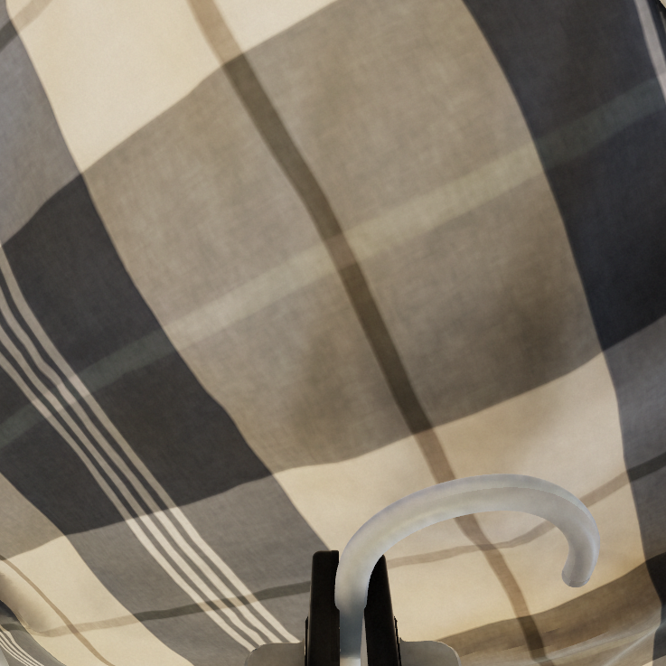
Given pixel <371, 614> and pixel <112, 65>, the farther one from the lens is pixel <112, 65>.
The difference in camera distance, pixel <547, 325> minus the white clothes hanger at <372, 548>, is 78mm.
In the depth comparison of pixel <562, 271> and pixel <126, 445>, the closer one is pixel <562, 271>.
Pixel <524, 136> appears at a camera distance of 137mm.
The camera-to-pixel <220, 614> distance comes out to 254mm.
